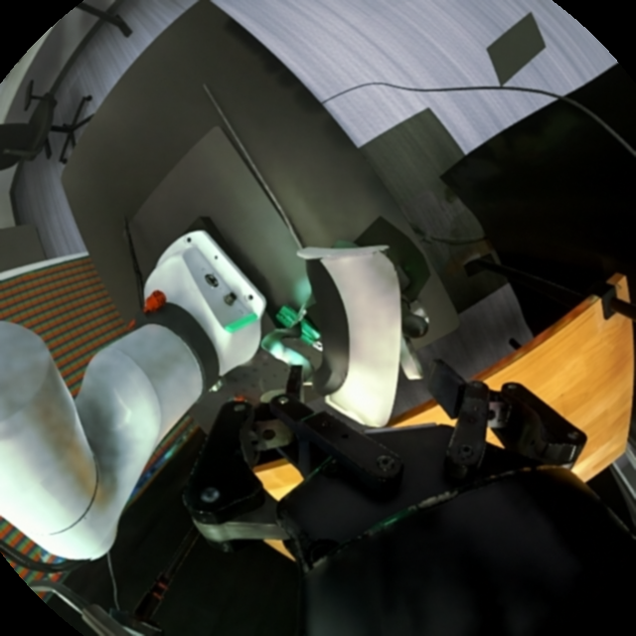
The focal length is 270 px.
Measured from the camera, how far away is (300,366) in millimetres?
153

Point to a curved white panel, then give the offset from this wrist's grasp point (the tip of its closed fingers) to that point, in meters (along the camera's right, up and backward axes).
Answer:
(367, 351), offset (0.006, 0.009, -0.027)

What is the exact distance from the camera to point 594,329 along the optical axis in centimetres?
31.6

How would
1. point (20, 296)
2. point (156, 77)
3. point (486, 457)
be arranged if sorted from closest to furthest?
point (486, 457) → point (156, 77) → point (20, 296)

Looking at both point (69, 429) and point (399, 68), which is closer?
point (69, 429)

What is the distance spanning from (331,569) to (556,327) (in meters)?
0.525

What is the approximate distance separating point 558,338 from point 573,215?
0.318 metres

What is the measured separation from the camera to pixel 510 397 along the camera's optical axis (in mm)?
102

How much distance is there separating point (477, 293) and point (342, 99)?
1.122 m

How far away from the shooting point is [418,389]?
1353 millimetres

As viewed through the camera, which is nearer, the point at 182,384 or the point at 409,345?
the point at 182,384

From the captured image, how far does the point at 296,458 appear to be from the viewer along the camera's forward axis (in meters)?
0.104

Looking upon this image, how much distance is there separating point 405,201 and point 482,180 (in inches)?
16.52

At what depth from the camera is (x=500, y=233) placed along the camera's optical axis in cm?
87.7

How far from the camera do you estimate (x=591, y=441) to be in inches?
14.73

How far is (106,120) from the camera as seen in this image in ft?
1.285

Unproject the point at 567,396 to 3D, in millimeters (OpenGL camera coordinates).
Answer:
(498, -155, -363)

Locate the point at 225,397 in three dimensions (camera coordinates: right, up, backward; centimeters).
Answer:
(-19.1, -16.4, -52.1)
